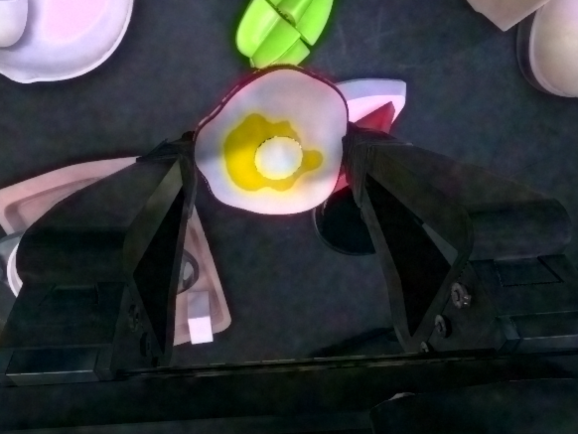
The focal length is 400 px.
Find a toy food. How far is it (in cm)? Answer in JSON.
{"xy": [296, 149], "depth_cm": 13.7}
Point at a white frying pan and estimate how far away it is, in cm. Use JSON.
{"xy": [72, 15], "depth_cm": 24.8}
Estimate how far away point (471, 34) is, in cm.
29.5
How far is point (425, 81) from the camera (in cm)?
31.2
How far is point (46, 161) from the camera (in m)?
0.303
